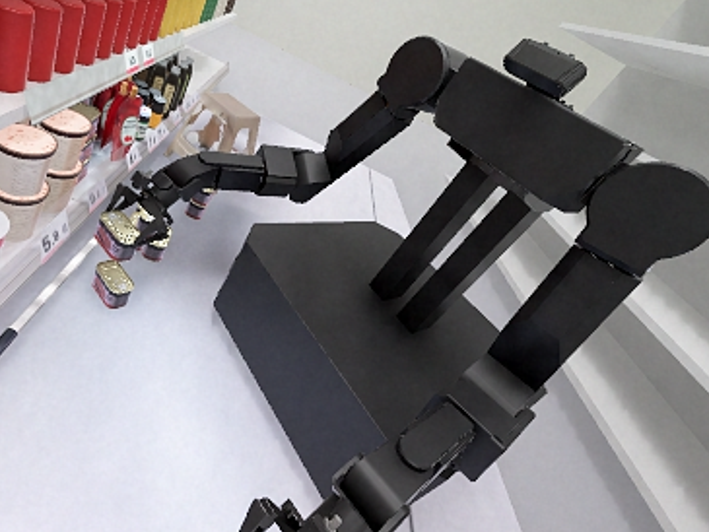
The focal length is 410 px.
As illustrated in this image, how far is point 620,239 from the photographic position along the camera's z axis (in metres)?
0.604

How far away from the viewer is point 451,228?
2.980 ft

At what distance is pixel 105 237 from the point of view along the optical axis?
736mm

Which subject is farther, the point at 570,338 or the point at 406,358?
the point at 406,358

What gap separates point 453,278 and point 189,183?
1.859 ft

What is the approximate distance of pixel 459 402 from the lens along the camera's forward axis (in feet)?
2.140

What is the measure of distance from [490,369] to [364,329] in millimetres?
232

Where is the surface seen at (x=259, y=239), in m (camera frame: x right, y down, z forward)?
(-0.212, -0.057, 0.893)

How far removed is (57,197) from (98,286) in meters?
0.213

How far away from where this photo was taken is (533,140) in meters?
0.655

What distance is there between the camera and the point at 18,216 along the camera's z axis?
620 mm

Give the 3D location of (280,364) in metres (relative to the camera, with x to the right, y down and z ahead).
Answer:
(-0.149, 0.195, 0.824)

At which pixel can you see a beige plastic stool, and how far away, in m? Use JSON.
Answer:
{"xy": [183, 140], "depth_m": 1.350}

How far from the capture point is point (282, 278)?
838 mm

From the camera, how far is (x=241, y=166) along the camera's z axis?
86.3cm

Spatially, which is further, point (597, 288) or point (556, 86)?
point (597, 288)

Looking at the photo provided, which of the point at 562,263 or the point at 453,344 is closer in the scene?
the point at 562,263

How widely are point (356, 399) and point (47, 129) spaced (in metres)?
0.730
